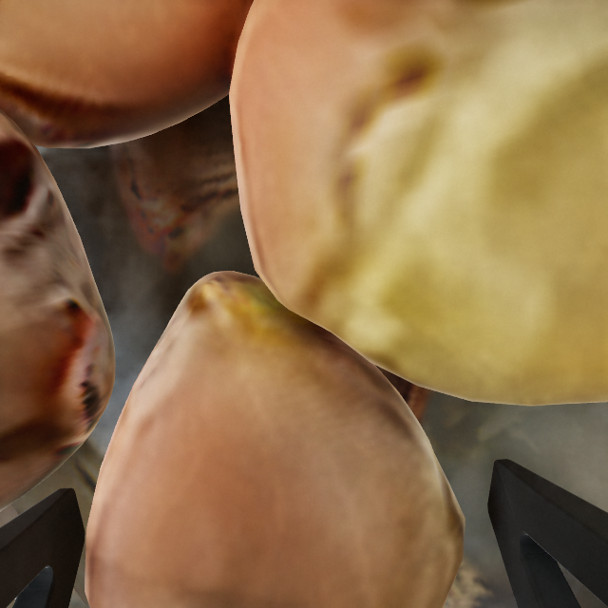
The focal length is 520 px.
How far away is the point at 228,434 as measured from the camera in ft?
0.29

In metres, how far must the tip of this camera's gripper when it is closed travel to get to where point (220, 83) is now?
0.09

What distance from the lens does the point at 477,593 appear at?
0.14m

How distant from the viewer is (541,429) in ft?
0.45

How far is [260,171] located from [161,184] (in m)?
0.08

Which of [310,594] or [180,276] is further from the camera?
[180,276]

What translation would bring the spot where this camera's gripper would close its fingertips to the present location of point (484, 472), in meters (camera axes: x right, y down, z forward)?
(0.052, 0.004, 0.029)

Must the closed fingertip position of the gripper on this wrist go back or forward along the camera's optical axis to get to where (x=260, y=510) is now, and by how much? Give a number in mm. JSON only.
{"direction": "back", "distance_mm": 26}

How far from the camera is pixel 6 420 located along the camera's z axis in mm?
105

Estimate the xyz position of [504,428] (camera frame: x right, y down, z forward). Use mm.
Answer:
(53, 33, 138)

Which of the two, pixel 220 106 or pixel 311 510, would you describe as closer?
pixel 311 510

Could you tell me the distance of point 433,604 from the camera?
0.10 meters

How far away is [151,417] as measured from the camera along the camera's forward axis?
9.2cm

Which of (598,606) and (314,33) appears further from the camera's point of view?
(598,606)

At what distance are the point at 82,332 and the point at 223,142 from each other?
6.7cm

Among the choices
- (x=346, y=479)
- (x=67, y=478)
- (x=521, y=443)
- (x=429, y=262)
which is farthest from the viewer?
(x=67, y=478)

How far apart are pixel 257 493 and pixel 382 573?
1.02 inches

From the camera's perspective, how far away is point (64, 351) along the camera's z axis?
0.350ft

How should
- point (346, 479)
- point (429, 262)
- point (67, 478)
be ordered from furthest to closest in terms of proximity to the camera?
point (67, 478) > point (346, 479) > point (429, 262)

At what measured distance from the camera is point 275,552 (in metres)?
0.09

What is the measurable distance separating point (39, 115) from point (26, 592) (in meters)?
0.09

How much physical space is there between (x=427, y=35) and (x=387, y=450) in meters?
0.07

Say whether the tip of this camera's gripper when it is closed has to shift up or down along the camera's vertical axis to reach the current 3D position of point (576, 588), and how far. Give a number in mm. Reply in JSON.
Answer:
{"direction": "down", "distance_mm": 34}

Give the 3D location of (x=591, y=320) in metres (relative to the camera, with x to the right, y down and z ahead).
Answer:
(0.037, 0.002, 0.068)

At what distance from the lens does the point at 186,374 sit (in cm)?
9.4

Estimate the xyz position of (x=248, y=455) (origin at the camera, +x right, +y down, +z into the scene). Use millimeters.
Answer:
(-9, 25, 87)

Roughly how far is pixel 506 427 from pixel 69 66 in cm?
13.0
